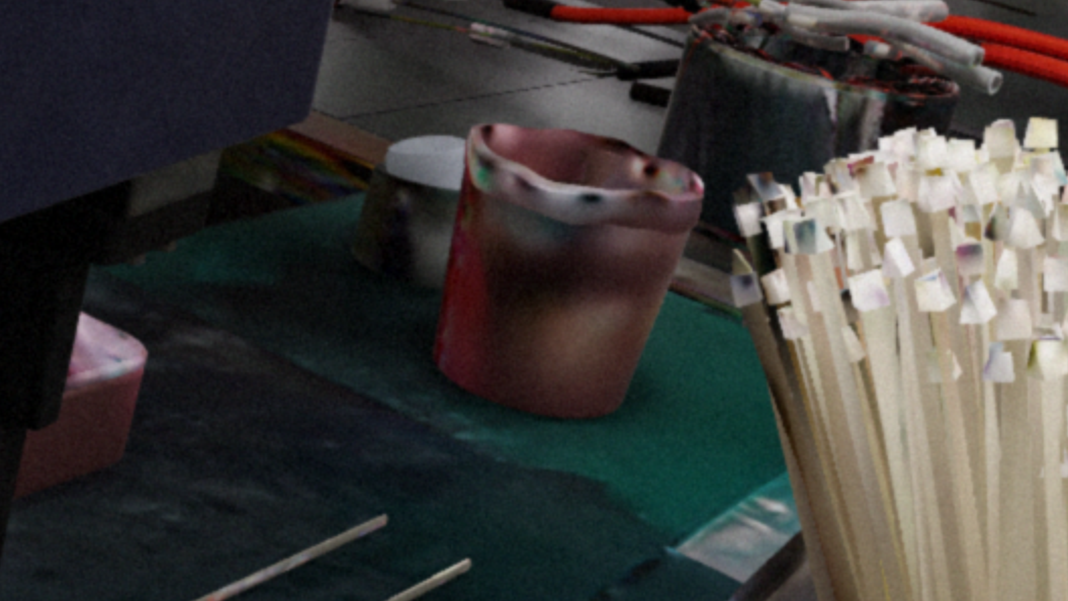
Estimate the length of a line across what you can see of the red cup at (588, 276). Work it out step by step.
Physical size ≈ 6.7 cm
Edges: (449, 255), (667, 289)
Size in the image = sqrt((667 - 449)^2 + (289 - 255)^2) = 221 px
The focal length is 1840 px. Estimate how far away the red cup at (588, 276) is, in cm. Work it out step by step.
Distance from the camera = focal length * physical size / size in the image = 1840 * 6.7 / 221 = 55.8 cm
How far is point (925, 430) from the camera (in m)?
0.281
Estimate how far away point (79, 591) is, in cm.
41.2
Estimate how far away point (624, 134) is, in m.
0.936
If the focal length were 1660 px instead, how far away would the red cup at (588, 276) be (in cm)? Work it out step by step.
Distance from the camera = focal length * physical size / size in the image = 1660 * 6.7 / 221 = 50.3 cm
